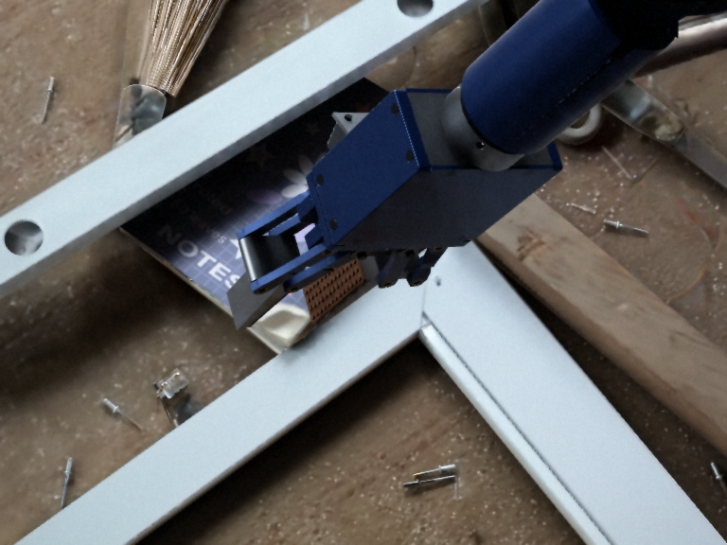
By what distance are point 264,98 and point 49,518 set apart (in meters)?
0.337

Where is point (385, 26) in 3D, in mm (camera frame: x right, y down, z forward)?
(16, -183, 1369)

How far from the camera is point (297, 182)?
1.357 m

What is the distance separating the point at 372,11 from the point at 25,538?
45.9 centimetres

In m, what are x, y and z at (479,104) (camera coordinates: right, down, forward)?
(0.049, -0.071, 0.779)

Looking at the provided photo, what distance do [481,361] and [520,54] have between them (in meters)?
0.591

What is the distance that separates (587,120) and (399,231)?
1.941 feet

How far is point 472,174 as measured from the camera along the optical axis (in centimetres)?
80.8

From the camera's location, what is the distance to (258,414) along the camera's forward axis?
129.9 centimetres

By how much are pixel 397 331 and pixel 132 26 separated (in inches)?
12.06

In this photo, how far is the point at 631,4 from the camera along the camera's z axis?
72.5 centimetres

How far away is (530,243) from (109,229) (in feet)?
0.991

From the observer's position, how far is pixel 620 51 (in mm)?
742

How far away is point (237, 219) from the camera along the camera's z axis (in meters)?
1.345

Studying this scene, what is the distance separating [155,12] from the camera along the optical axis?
1387mm

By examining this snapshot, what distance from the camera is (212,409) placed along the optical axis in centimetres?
129.7

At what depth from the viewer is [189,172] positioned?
4.333 feet

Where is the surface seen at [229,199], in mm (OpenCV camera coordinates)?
(-98, -54, 1351)
